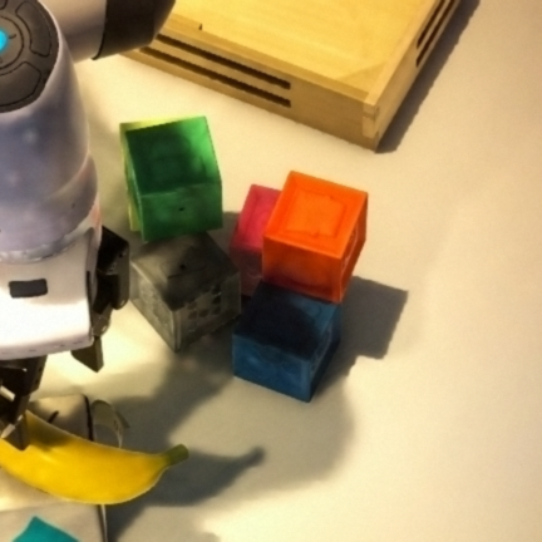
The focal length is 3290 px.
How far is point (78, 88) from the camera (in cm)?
174.0
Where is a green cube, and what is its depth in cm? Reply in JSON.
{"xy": [190, 186], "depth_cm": 210.7}
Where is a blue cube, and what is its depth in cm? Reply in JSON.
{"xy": [285, 345], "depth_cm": 210.3}
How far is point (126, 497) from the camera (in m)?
2.008
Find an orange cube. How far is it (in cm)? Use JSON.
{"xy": [311, 262], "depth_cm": 209.2}
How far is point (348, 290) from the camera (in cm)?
218.5
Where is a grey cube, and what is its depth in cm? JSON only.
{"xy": [177, 284], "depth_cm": 213.5}
